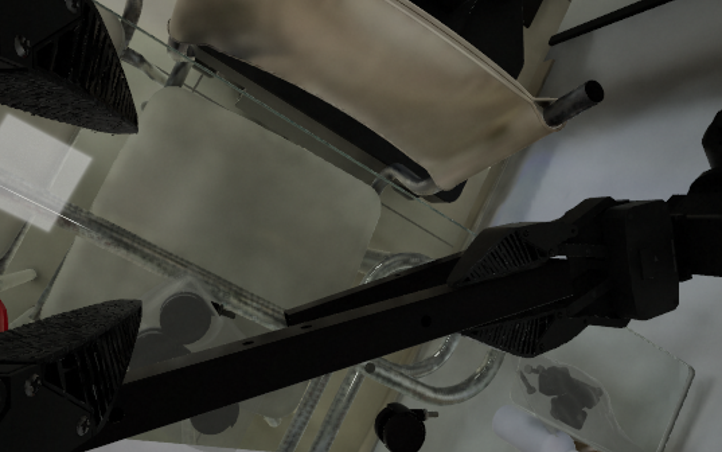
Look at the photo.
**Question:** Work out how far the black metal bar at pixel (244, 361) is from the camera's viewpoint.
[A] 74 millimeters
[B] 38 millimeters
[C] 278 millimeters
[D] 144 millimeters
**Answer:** [C] 278 millimeters

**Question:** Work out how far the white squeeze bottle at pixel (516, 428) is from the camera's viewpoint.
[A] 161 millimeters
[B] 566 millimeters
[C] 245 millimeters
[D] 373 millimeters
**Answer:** [B] 566 millimeters

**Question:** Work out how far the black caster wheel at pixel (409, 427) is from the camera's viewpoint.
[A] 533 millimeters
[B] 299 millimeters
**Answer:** [A] 533 millimeters

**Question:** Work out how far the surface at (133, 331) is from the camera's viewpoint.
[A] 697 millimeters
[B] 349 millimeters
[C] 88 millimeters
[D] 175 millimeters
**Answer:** [D] 175 millimeters

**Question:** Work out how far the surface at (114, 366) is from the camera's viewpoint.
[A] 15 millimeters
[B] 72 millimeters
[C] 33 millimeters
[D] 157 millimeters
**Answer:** [D] 157 millimeters

